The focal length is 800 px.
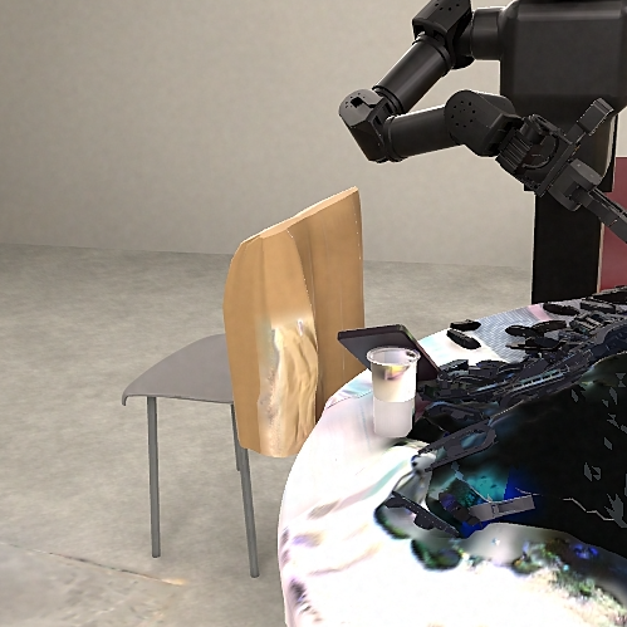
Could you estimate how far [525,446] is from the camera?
0.729m

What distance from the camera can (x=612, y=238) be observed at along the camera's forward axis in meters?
2.462

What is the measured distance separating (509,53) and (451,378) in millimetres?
895

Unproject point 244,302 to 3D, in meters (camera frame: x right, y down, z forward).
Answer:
(-0.137, -0.022, 1.593)

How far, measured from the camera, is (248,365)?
5.378 ft

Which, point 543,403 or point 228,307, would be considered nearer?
point 543,403

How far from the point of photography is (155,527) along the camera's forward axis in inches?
77.63

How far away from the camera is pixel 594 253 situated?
182.4 cm

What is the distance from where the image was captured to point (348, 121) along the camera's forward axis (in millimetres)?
1466

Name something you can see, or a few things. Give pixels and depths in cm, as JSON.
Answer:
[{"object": "translucent cup", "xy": [401, 361], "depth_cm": 85.2}, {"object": "grey chair", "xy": [209, 373], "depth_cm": 201.9}]

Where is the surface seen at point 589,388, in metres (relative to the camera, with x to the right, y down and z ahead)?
(0.266, 0.073, 0.764)

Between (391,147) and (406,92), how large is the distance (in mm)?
184

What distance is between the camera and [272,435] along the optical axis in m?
1.654

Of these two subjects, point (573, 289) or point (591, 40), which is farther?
point (573, 289)

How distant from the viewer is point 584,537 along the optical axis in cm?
64.2

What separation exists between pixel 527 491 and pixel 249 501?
1231mm

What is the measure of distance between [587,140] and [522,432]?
3.322ft

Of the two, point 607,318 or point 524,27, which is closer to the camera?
point 607,318
